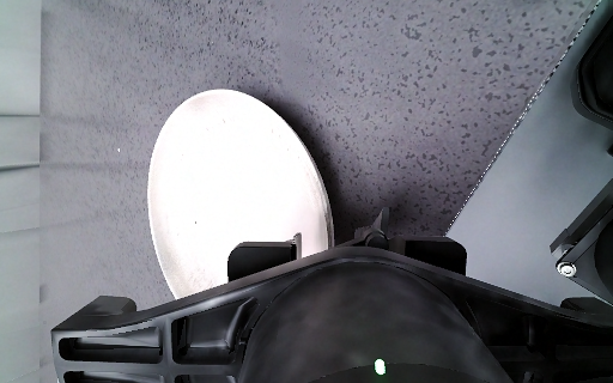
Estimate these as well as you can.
Q: Check if pixel <505, 172> is closer to camera than pixel <592, 277>.
(A) Yes
(B) No
A: B
Q: Which lies at a shorter distance from the camera: pixel <557, 364> or pixel <241, 163>?
(A) pixel <557, 364>
(B) pixel <241, 163>
A: A
Q: Could you check which is nearer to the camera, pixel <169, 247> or pixel <293, 254>?
(A) pixel <293, 254>
(B) pixel <169, 247>
A: A
Q: What's the straight distance from pixel <293, 254> over to pixel <492, 314>?
(A) 2.0 centimeters
(B) 3.5 centimeters
(C) 11.2 centimeters
(D) 6.3 centimeters
A: D
Q: camera to pixel <492, 314> distance pls
(A) 8.2 centimeters
(B) 17.6 centimeters
(C) 3.9 centimeters
A: A
